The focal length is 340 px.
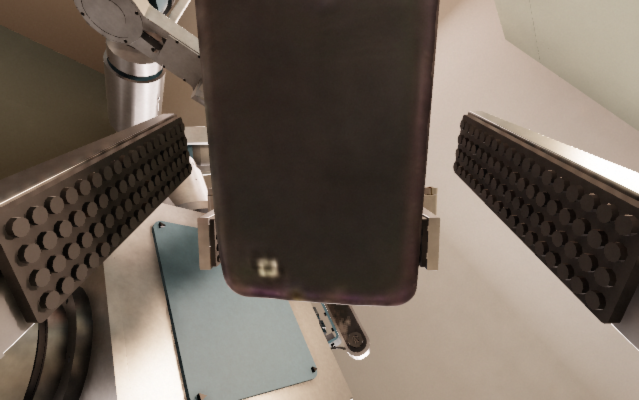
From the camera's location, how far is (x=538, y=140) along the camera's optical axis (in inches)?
3.17

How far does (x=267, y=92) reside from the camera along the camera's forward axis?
122mm

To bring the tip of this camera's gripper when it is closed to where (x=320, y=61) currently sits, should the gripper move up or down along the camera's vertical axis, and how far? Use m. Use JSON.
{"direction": "up", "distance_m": 0.022}

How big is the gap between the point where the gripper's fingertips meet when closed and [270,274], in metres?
0.06

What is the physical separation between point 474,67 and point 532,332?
4.160ft

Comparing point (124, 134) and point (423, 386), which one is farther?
point (423, 386)

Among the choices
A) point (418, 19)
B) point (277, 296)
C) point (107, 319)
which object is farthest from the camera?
point (107, 319)

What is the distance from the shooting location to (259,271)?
0.14 metres

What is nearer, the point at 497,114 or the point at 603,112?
the point at 603,112

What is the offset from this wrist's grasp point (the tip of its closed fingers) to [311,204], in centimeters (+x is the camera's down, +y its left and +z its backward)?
(2.8, 0.4, -0.1)

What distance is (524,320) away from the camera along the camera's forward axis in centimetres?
138.7

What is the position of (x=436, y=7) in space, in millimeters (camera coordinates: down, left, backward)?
(-63, -39, -113)

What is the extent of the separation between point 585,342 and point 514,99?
1053mm

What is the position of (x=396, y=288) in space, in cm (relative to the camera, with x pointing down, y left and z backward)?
(3.7, -3.2, -14.4)

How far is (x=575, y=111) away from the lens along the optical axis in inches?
57.11

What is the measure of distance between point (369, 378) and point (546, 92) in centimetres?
157.5

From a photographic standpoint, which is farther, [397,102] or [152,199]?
[397,102]

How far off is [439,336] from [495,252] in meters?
0.45

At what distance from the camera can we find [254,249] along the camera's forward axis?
0.14m

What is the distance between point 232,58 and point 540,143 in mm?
97

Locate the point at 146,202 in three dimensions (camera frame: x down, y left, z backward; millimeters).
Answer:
(1, 47, -92)

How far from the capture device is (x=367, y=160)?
12.8 cm

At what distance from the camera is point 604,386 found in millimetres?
1205

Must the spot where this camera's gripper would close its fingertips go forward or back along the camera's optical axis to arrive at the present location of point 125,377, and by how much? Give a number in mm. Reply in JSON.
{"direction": "forward", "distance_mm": 124}

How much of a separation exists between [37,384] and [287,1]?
332mm

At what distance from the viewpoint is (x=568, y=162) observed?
2.65 inches

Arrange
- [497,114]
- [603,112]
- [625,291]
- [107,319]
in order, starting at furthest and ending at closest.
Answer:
[497,114] > [603,112] > [107,319] > [625,291]
